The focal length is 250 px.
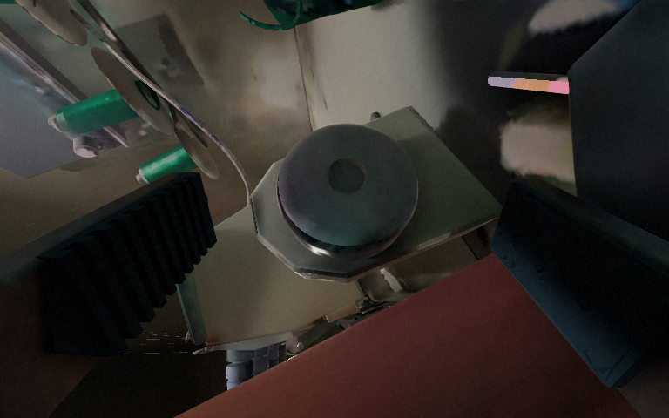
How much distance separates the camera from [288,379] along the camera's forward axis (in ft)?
0.33

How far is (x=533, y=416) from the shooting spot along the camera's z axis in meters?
0.08

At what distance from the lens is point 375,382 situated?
0.288 feet

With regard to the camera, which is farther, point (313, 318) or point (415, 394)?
point (313, 318)

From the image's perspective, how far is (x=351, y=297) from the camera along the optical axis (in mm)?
204

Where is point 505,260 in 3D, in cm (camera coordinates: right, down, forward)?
(4.8, 1.5, 7.2)

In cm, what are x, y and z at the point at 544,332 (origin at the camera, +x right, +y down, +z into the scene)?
(7.2, 4.2, 8.7)

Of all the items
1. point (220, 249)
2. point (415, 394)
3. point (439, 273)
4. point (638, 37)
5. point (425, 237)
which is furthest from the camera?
point (220, 249)

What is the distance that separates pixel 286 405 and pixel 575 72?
5.53 inches

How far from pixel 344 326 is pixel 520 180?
1.170 feet

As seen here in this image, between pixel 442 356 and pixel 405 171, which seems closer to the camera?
pixel 442 356

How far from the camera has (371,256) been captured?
14.4 centimetres

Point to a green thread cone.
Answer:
(66, 117)

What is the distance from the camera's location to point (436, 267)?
19.3 centimetres

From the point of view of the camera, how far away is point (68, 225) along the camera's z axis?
4.7 centimetres

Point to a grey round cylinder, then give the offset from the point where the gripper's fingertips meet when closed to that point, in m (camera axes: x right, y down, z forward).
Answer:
[366,177], offset (0.012, -0.017, 0.051)

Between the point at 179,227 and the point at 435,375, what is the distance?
91 millimetres

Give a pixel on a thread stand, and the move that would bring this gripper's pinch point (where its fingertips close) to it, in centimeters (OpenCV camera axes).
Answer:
(114,67), offset (-26.6, -17.0, 22.6)

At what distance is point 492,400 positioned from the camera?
0.258ft
